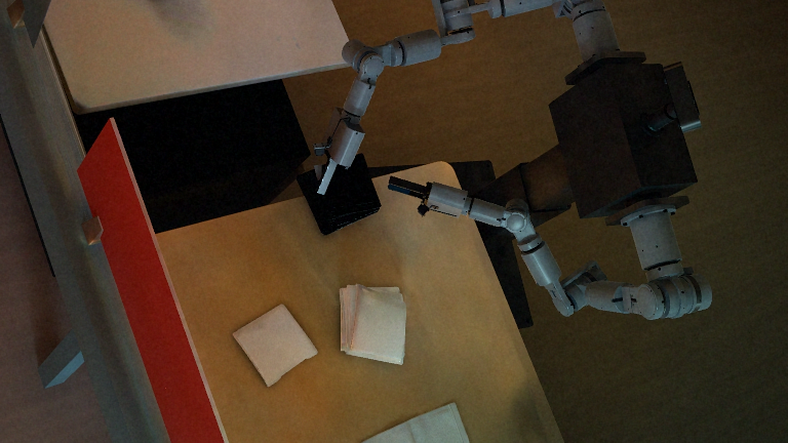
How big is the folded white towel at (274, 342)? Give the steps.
Actual size ≈ 14.1 cm
Opposite edges: (257, 317), (292, 367)
Size in the image = √((292 - 257)² + (367 - 317)²) = 61 px
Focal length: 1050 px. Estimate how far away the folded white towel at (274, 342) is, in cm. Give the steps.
Distance = focal length · actual size / size in the image = 1050 · 14.1 / 61 = 242.7 cm
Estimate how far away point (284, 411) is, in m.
2.398
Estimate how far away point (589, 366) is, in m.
3.761
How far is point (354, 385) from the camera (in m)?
2.498
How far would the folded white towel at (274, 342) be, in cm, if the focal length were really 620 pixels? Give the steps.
Distance = focal length · actual size / size in the image = 620 · 14.1 / 61 = 143.3 cm
